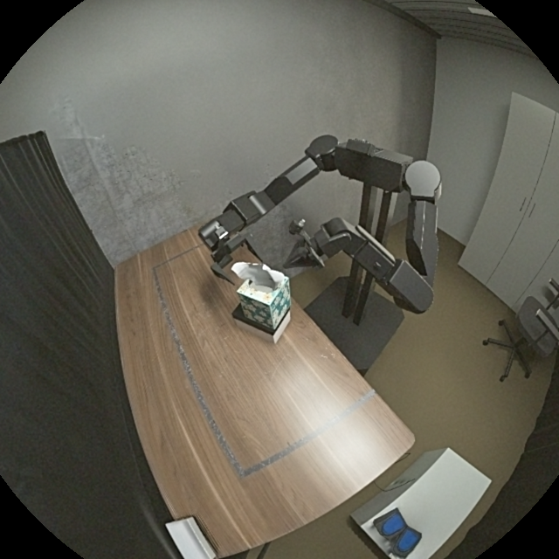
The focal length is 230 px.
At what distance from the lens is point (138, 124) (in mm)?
830

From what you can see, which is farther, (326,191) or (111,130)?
(326,191)

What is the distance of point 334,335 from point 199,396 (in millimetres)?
1005

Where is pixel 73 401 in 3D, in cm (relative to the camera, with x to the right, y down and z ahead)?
(-49.4, 29.3, 35.5)

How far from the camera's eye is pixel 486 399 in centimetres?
112.3

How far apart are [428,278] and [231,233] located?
2.109 ft

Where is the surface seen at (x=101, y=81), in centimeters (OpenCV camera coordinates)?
(-82.1, -91.4, 57.7)

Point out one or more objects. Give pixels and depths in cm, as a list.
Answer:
- teal floral tissue box (265, 312): 66.7 cm
- white box (257, 332): 77.8 cm
- black box lid (239, 312): 77.6 cm

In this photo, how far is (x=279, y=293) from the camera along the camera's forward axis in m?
0.658

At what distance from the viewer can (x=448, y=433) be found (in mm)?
1055

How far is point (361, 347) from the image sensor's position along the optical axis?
137.6cm

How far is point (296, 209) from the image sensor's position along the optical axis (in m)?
1.721

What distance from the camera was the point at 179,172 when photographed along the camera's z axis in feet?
3.651

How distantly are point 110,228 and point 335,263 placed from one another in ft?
6.326

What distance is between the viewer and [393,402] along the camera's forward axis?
4.284 feet

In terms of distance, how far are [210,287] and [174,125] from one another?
0.858 metres

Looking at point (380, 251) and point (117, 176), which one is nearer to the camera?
point (380, 251)

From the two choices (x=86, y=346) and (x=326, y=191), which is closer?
(x=86, y=346)
